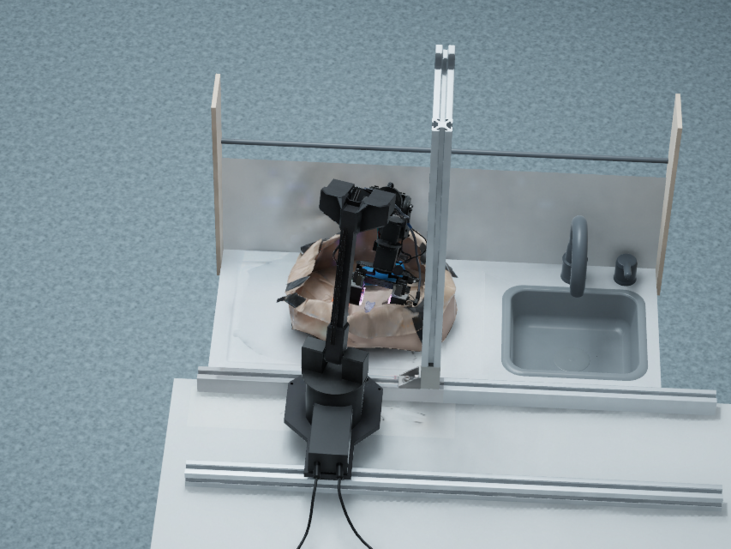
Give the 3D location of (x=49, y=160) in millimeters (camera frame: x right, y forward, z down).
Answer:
(-675, 5982, -243)

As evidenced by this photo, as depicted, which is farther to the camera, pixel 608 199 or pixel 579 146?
pixel 579 146

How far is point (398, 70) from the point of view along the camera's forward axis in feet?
20.451

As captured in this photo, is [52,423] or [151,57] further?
[151,57]

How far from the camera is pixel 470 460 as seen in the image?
434.5cm

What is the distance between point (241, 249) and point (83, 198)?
1287 millimetres

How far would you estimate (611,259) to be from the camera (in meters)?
4.648

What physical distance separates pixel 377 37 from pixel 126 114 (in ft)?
2.032

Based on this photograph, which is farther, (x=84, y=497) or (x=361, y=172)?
(x=84, y=497)

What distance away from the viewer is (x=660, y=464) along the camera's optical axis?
4.346 m

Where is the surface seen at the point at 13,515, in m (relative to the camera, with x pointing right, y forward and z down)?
(-0.657, 5.224, 0.448)

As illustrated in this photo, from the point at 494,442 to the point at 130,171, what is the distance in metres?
1.801

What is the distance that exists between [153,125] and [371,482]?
1976mm

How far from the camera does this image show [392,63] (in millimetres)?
6251

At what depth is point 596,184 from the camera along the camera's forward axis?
14.896 feet

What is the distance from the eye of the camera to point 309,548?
4203 mm

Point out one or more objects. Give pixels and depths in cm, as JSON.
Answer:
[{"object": "tap knob", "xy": [629, 262], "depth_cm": 460.3}]

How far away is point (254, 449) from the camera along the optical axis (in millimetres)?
4354
